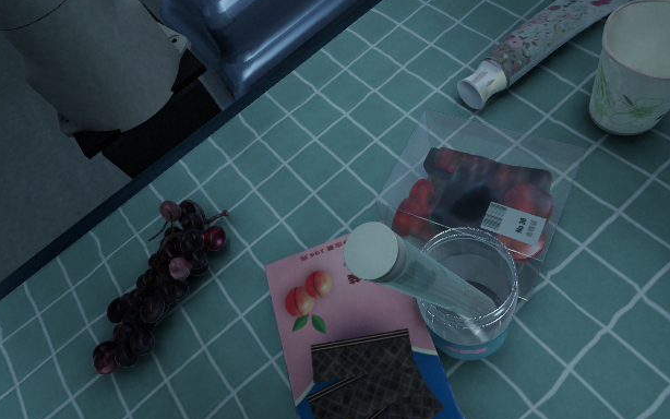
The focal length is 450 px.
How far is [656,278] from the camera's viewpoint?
314 millimetres

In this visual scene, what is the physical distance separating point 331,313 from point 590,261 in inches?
7.67

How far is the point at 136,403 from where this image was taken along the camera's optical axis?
370 mm

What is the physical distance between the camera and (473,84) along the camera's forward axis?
389 millimetres

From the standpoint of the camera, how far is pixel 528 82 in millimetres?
414

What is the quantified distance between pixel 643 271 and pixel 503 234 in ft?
0.42

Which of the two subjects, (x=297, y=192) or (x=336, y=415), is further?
(x=297, y=192)

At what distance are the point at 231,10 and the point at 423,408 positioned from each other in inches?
19.42

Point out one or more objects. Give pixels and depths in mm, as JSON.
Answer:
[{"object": "white floral toothpaste tube", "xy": [527, 54], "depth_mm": 395}, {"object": "clear cylinder", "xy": [411, 282], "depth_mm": 168}, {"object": "white paper cup", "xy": [637, 36], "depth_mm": 345}]

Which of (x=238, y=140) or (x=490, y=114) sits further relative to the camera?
(x=238, y=140)

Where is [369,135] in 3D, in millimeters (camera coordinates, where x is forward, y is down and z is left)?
(433, -71, -33)

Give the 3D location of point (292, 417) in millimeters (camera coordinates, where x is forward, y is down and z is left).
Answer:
(335, 154, 31)

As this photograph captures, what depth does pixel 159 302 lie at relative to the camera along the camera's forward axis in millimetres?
373

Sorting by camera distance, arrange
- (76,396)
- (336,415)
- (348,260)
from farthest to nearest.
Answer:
1. (76,396)
2. (336,415)
3. (348,260)

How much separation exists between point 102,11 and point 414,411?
458mm

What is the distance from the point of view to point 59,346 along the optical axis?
1.358ft

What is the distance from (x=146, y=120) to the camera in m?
0.53

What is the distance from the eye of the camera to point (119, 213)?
46.9 cm
